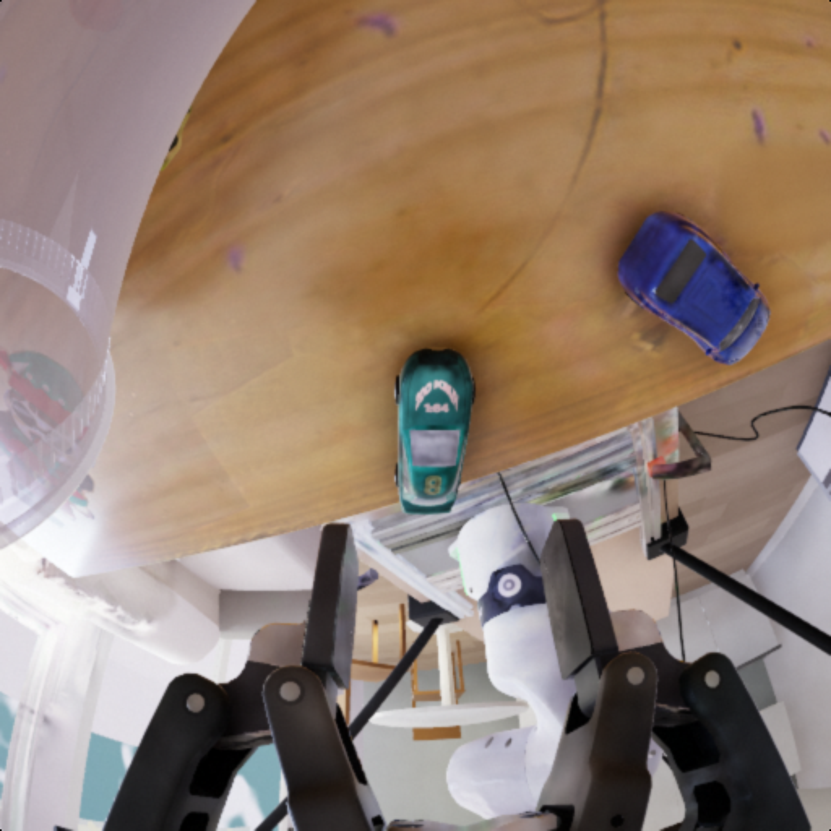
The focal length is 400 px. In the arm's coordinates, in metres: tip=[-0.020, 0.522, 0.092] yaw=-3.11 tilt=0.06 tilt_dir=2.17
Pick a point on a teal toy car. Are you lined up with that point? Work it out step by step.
Teal toy car: pixel (426, 481)
Spot straight below the gripper: (443, 454)
Offset right in the image ~ -0.005 m
Offset up in the image ~ -0.010 m
Image right, in the arm's axes = (cos(yaw), sin(yaw)) = (cos(-3.11), sin(-3.11)) = (-1.000, -0.032)
Image up, in the arm's axes = (-sin(yaw), cos(yaw)) = (0.032, -1.000)
Move = offset right * image right + offset up * image up = -0.005 * (-1.000, -0.032) + (-0.010) * (0.032, -1.000) = (0.005, 0.010) m
New position = tip + move = (-0.020, 0.522) + (0.005, 0.010) = (-0.015, 0.532) m
Length of the move = sqrt(0.005**2 + 0.010**2) = 0.011 m
Lined up (within 0.02 m)? 0.011 < 0.02, so yes
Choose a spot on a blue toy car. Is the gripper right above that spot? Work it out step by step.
Blue toy car: pixel (732, 317)
Spot straight below the gripper: (443, 454)
Offset right in the image ~ 0.086 m
Offset up in the image ~ 0.056 m
Image right, in the arm's axes = (cos(yaw), sin(yaw)) = (cos(-3.11), sin(-3.11)) = (-1.000, -0.032)
Image up, in the arm's axes = (-sin(yaw), cos(yaw)) = (0.032, -1.000)
Move = offset right * image right + offset up * image up = 0.086 * (-1.000, -0.032) + 0.056 * (0.032, -1.000) = (-0.084, -0.059) m
New position = tip + move = (-0.020, 0.522) + (-0.084, -0.059) = (-0.104, 0.463) m
Length of the move = sqrt((-0.084)**2 + (-0.059)**2) = 0.103 m
Lined up (within 0.02 m)? 0.103 >= 0.02, so no
